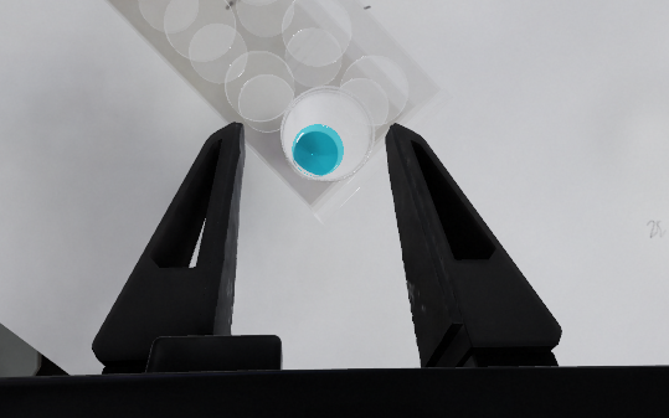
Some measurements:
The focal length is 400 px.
farther item, the surface at column 78, row 165 vs the test tube at column 329, row 133	the surface at column 78, row 165
the surface at column 471, row 32 camera depth	25 centimeters
the surface at column 435, row 180 distance from lens	10 centimeters
distance camera to the surface at column 116, row 295	24 centimeters
distance from camera to the surface at column 390, row 258	26 centimeters
